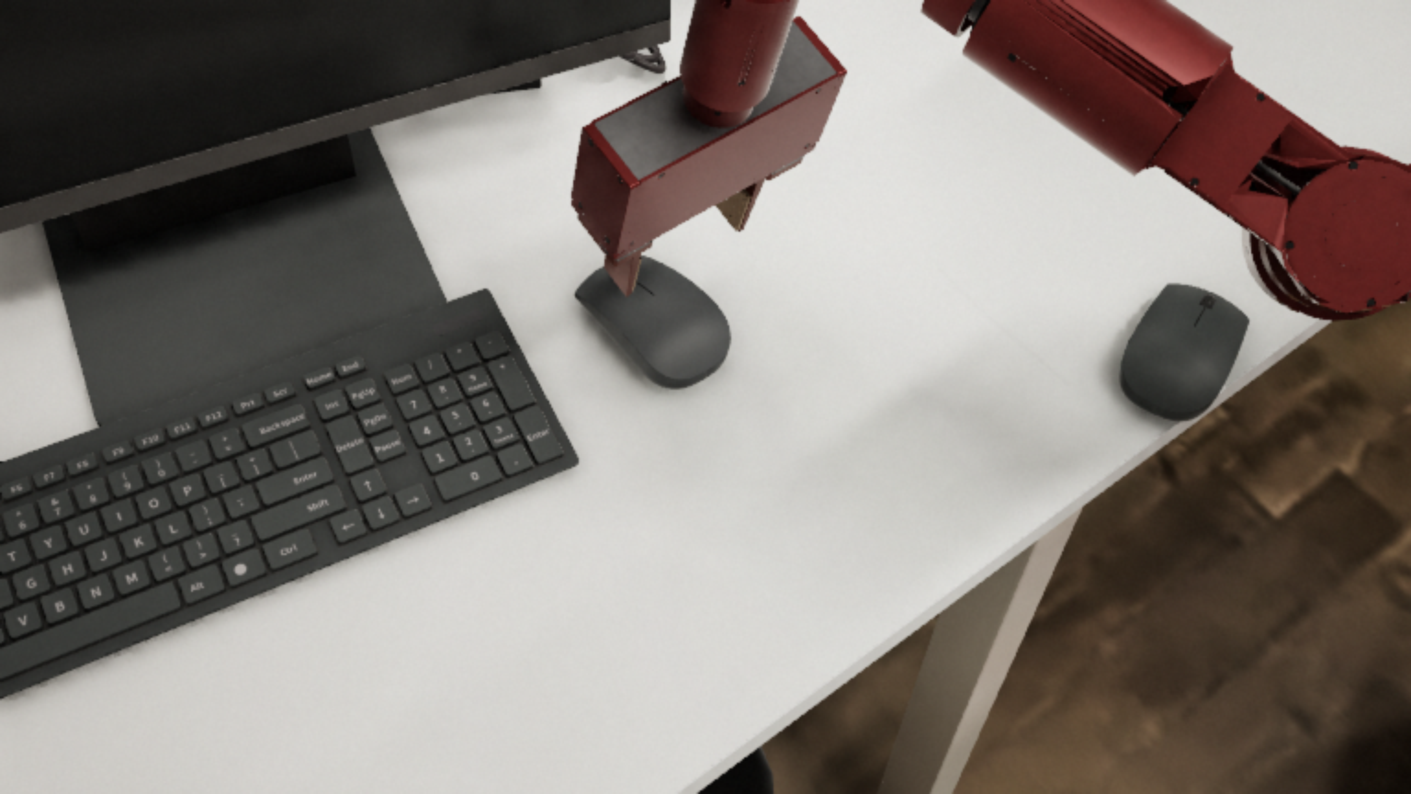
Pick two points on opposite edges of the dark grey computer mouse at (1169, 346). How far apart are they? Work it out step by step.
Actual span ~ 6.2 cm
Edge pixels: (1135, 329), (1228, 376)
Span in pixels = sqrt((1228 - 1135)**2 + (376 - 329)**2) = 104 px
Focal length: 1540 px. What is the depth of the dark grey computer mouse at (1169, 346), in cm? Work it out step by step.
Distance from the camera = focal length * actual span / span in pixels = 1540 * 6.2 / 104 = 91.8 cm
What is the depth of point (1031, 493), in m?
0.91
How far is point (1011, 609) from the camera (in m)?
1.11
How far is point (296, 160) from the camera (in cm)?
99.8
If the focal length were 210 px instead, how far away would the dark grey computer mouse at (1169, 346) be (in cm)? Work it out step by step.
Distance from the camera = focal length * actual span / span in pixels = 210 * 6.2 / 104 = 12.5 cm
